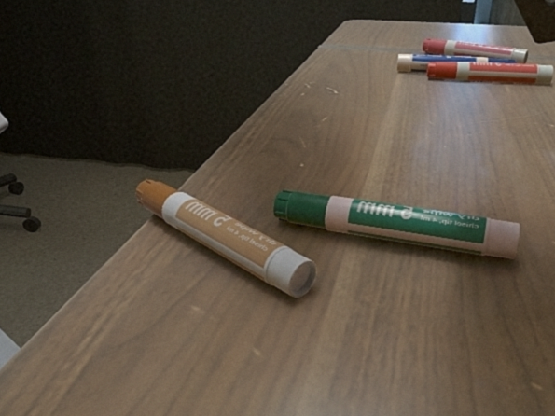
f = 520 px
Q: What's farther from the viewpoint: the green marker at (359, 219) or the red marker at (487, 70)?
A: The red marker
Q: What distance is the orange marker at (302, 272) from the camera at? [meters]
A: 0.220 m
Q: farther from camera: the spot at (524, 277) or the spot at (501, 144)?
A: The spot at (501, 144)
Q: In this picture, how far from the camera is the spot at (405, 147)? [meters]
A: 0.363 m
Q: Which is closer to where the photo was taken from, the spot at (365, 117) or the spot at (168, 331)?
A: The spot at (168, 331)
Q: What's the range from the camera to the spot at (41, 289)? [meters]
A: 1.697 m
